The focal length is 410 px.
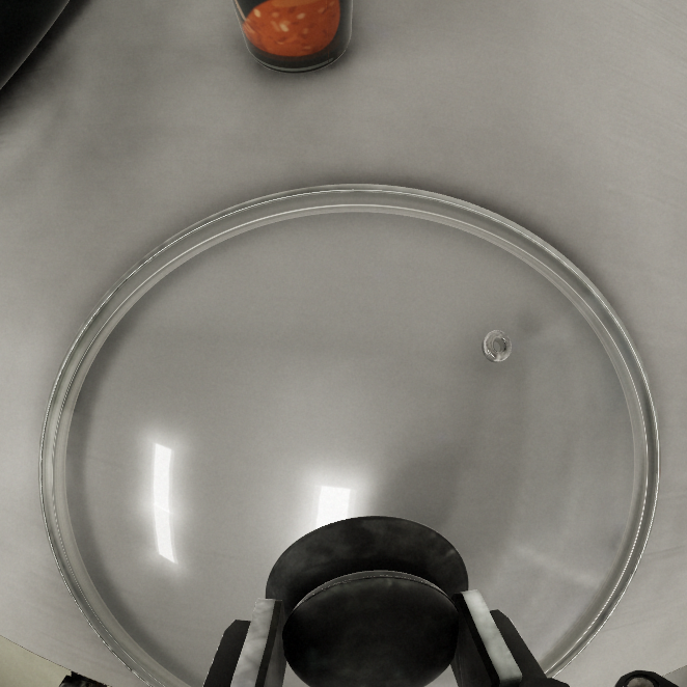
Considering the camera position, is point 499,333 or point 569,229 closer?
point 499,333

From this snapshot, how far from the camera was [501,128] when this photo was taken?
13.1 cm

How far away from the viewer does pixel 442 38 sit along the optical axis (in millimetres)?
129

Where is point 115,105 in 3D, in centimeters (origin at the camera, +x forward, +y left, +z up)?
(12.7, 9.0, 9.4)

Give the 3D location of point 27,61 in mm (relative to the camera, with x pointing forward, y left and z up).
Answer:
(124, 153, 135)

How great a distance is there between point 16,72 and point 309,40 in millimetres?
154

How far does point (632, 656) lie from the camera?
0.480 feet

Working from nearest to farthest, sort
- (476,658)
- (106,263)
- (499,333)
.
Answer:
1. (476,658)
2. (499,333)
3. (106,263)

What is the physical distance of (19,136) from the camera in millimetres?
126

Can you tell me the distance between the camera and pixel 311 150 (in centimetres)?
13.0

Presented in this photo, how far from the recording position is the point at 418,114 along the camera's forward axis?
13.1cm

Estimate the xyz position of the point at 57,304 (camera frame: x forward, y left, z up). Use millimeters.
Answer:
(131, 109, 14)

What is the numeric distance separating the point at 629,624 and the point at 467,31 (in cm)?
29.2

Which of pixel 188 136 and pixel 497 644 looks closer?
pixel 497 644

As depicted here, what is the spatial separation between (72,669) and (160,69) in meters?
0.296

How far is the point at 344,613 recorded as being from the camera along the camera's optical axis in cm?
7.9

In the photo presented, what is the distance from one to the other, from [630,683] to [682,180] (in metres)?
0.193

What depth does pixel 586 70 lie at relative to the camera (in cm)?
13.1

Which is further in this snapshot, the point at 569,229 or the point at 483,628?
the point at 569,229

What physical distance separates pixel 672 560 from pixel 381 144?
0.238 metres

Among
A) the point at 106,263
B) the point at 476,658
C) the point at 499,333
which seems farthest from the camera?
the point at 106,263

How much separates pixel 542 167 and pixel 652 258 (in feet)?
0.203

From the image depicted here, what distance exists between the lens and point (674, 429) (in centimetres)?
13.9
